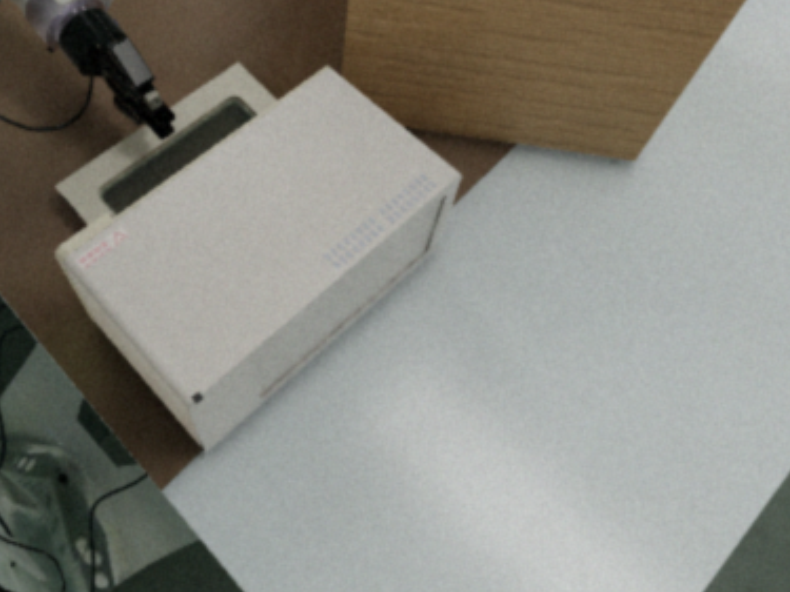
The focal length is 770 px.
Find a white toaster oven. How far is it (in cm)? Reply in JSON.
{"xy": [226, 308], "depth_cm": 72.9}
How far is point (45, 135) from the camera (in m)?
1.059
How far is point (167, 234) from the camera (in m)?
0.769
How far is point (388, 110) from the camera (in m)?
1.032
